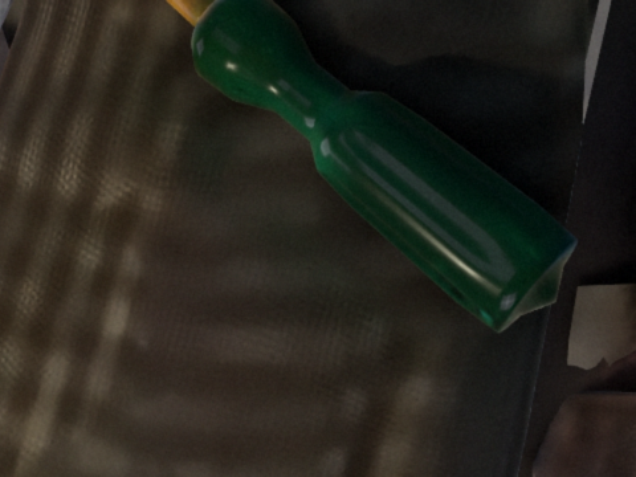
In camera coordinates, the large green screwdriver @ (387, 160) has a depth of 16.2 cm.
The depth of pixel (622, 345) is 31.4 cm.
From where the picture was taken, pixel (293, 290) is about 18.3 cm away.
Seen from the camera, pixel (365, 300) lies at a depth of 17.9 cm.
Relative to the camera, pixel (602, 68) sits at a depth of 28.1 cm.
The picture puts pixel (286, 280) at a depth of 18.3 cm.
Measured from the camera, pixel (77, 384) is 20.2 cm away.
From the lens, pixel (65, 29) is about 21.0 cm away.
